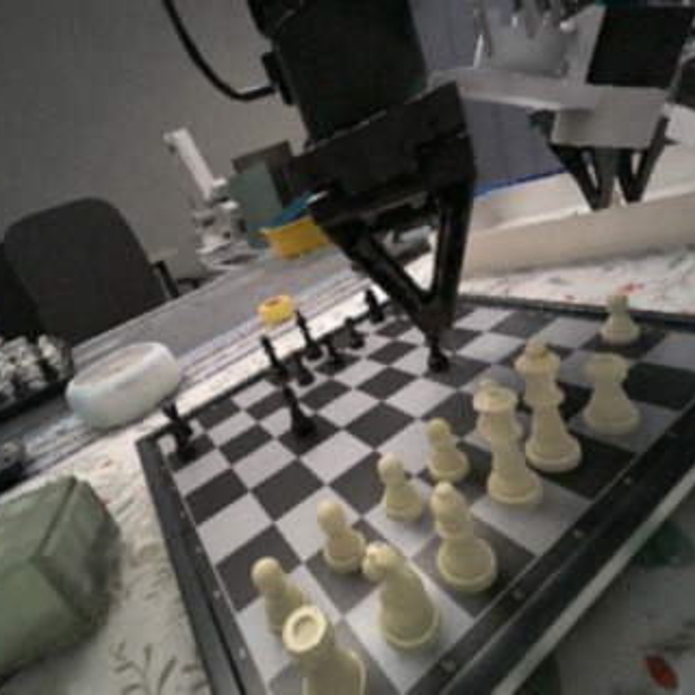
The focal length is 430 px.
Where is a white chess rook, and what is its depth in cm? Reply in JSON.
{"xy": [300, 641], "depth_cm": 10.3}
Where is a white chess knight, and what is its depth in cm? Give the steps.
Pixel: (409, 620)
Edges: (387, 545), (419, 653)
Apparent size = sqrt((419 - 387)**2 + (653 - 545)**2) = 113 px
Actual size ~ 3.1 cm
Distance from the camera = focal length * actual size / apparent size = 430 * 3.1 / 113 = 11.8 cm
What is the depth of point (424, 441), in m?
0.19
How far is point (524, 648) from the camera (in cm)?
10.7
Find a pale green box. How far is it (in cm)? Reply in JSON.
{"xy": [22, 550], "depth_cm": 17.8}
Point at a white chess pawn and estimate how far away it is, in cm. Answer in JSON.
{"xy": [274, 600], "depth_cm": 13.3}
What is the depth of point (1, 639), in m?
0.18
